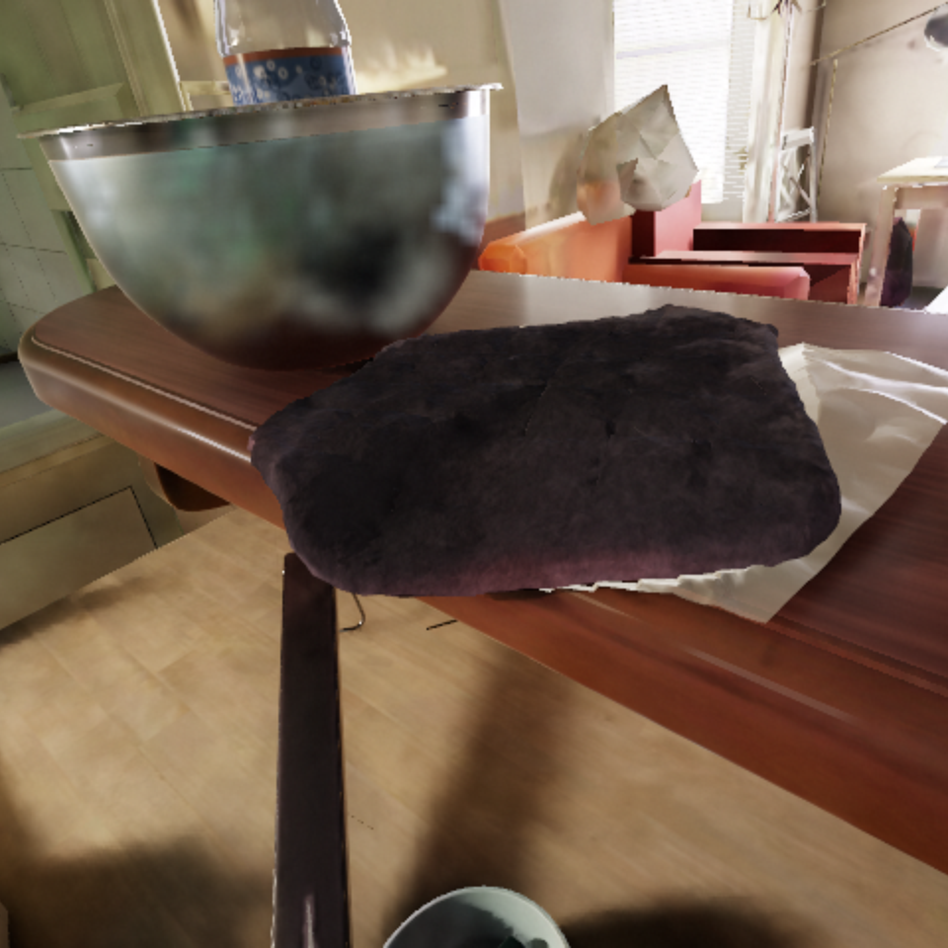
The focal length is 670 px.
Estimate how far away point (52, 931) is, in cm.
26.4
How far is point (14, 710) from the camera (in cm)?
37.1
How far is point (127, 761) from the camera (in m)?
0.333
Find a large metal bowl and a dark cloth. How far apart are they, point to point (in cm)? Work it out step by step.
Large metal bowl: pixel (283, 186), depth: about 25.1 cm
Dark cloth: pixel (455, 415), depth: about 22.9 cm
Difference across the image: about 10.9 cm
Depth difference = 25.1 - 22.9 = 2.2 cm
Distance = sqrt(difference across the image^2 + depth difference^2) = sqrt(10.9^2 + 2.2^2) = 11.1 cm
